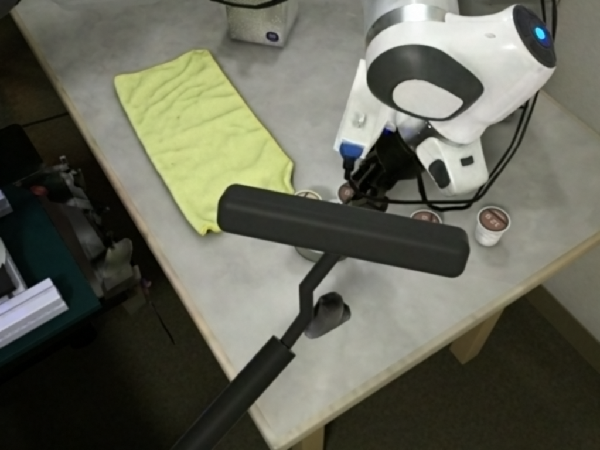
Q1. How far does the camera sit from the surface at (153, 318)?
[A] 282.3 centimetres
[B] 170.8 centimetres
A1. B

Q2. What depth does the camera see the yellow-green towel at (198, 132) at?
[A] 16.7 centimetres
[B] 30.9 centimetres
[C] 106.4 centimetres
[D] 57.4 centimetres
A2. C

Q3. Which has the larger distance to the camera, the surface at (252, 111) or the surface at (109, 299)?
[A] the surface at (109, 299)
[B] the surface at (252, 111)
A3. B

